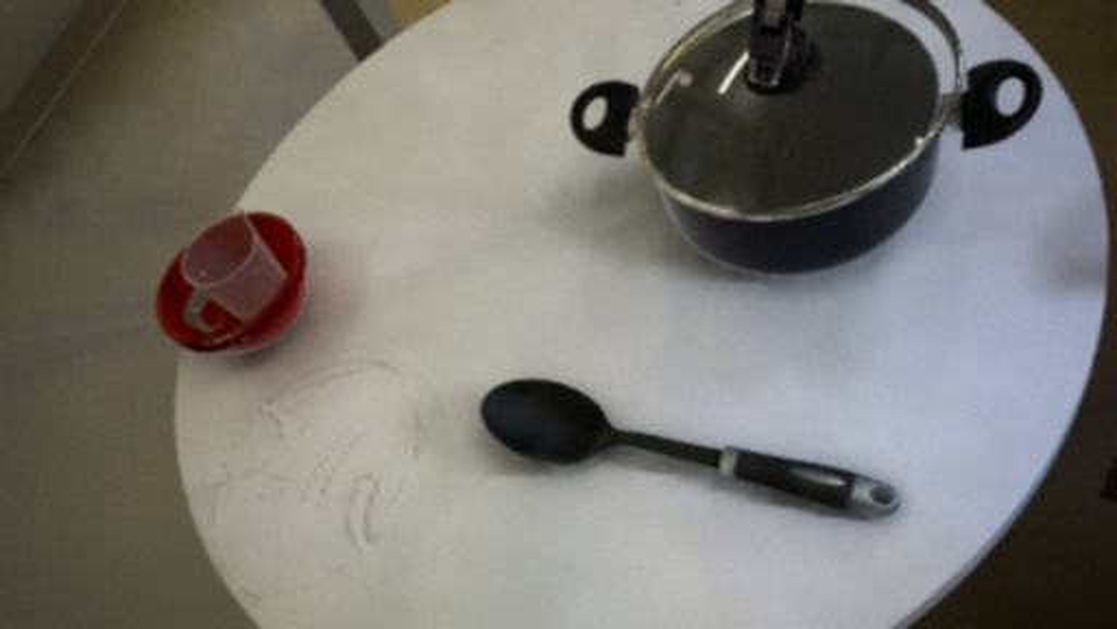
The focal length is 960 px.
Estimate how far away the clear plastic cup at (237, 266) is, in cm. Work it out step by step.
True size ≈ 9.2 cm
Opposite edges: (187, 299), (268, 247)
Size in the image = √((268 - 187)² + (299 - 247)²) = 96 px
Distance = focal length × true size / size in the image = 960 × 9.2 / 96 = 92.0 cm
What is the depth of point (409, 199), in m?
1.05
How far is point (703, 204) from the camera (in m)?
0.71
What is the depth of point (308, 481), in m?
0.89
